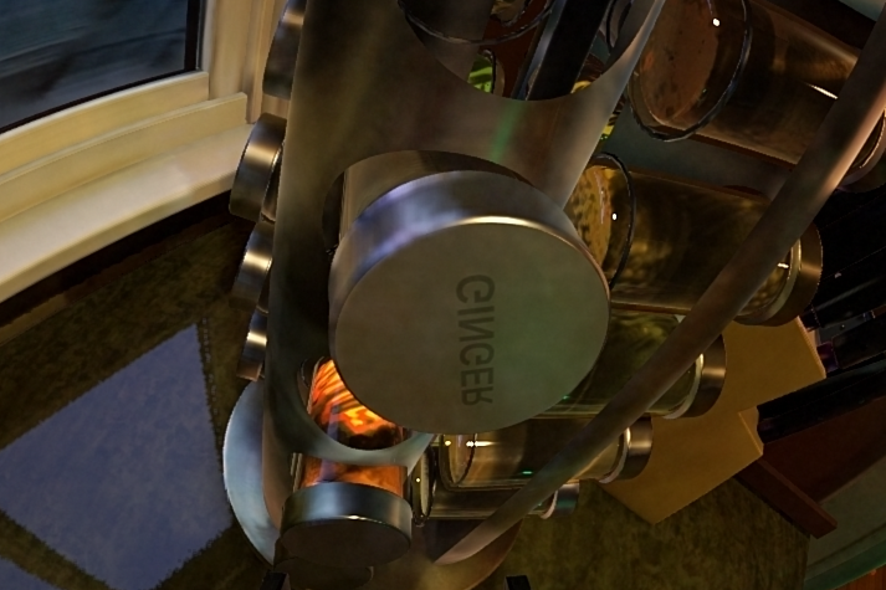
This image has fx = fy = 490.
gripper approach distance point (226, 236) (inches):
11
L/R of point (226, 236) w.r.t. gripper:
left
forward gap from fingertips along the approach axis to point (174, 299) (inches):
9
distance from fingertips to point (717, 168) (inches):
7
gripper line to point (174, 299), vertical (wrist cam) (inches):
3 up
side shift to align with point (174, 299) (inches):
7 to the left
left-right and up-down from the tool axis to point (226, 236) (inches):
6 to the left, then 5 up
